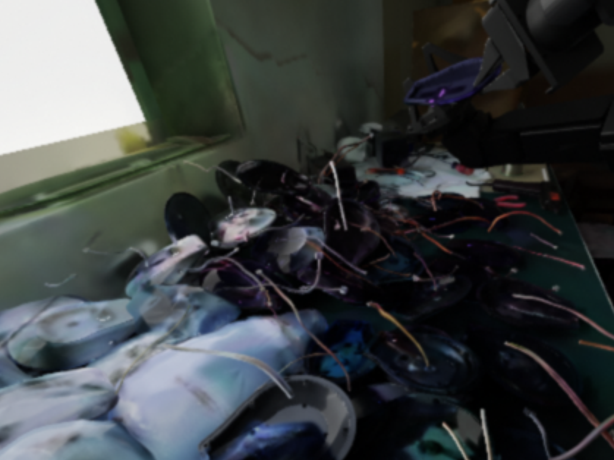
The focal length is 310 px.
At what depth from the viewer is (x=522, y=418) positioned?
0.245 meters

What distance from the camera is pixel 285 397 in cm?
25.8

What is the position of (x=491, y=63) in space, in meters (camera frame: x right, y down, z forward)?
(0.192, -0.162, 0.320)

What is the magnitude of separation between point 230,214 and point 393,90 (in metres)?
1.680

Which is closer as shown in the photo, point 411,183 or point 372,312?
point 372,312

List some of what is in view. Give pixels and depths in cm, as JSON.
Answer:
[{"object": "dark rounded shell", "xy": [435, 437], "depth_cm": 21.2}, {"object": "white sheet", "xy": [452, 175], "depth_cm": 83.7}]

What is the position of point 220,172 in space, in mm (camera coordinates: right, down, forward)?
(-137, -86, 568)

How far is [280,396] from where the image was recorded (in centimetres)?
25.9

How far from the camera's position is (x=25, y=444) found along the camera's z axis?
199 millimetres

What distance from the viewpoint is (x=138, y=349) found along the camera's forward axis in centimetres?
32.3

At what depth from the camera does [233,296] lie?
15.19 inches

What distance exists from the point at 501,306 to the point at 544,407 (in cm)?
14.3

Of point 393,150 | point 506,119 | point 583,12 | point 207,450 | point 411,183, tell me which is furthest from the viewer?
point 393,150

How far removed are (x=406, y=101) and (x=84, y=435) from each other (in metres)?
0.481

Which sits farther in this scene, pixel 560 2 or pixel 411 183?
pixel 411 183

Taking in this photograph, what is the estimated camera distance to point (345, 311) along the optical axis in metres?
0.429

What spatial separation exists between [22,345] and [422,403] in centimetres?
39.4

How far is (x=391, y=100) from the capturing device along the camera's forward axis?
1.842 metres
